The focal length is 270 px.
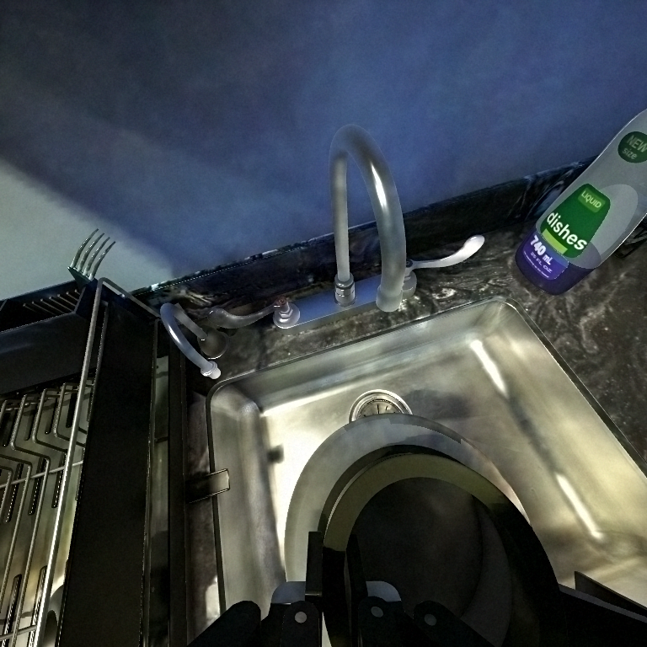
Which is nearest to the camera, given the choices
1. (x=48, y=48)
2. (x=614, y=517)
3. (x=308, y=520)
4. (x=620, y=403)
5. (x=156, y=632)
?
(x=308, y=520)

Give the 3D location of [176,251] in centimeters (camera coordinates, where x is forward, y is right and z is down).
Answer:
(36.9, -20.1, -9.8)

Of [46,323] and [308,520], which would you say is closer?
[308,520]

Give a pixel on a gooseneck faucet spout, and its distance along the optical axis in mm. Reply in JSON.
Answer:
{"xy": [391, 251], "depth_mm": 181}

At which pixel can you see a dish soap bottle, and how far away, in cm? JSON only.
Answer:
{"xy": [577, 247], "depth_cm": 36.1}

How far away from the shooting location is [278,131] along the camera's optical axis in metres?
0.28

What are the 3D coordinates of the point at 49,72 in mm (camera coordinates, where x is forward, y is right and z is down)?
(206, -209, -191)

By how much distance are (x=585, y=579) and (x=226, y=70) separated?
1.543ft

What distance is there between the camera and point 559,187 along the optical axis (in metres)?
0.46

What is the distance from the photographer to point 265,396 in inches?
20.74

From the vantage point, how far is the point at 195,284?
1.356ft

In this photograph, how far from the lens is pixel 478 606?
0.21 meters

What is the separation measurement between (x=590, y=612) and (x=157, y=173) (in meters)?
0.43

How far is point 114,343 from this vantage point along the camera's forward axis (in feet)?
1.02

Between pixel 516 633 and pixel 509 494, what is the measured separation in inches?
2.55

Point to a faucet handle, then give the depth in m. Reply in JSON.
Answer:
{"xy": [214, 314], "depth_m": 0.359}

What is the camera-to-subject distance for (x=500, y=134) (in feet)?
1.18

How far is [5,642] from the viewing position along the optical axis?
291mm

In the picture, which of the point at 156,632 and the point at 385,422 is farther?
the point at 156,632

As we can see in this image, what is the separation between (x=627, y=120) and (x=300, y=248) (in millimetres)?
519

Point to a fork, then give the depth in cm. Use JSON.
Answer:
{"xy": [77, 275], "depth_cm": 29.5}

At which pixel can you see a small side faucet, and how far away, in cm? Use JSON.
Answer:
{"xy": [212, 344], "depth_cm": 42.6}
